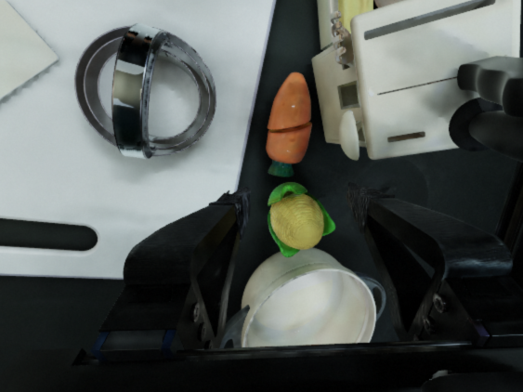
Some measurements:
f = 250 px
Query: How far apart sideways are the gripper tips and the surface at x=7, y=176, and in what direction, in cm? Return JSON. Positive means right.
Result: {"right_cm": -19.4}
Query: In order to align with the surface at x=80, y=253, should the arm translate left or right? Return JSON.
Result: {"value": "left"}
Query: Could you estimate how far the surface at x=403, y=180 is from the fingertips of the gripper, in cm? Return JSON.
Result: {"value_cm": 17.1}
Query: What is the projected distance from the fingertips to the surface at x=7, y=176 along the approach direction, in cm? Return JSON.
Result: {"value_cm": 2.1}
